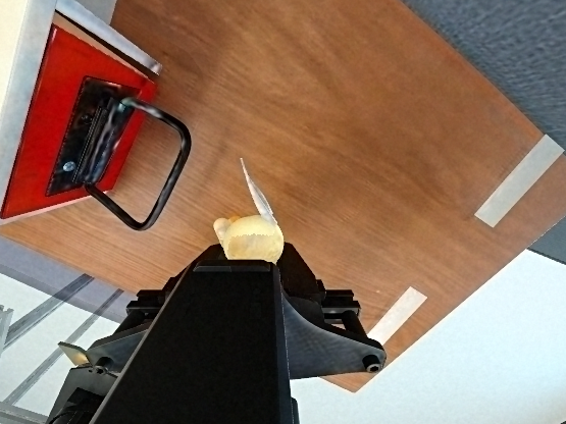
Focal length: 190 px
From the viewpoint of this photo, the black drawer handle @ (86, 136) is 11.7 cm away.
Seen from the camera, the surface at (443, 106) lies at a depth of 18.6 cm.
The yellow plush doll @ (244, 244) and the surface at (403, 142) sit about 18.8 cm from each other.
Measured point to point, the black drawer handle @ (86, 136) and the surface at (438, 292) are 38.9 cm apart.
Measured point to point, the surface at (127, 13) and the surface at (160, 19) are 2.6 cm apart.
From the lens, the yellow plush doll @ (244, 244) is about 9.0 cm away.
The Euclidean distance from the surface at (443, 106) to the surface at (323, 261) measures 19.0 cm.
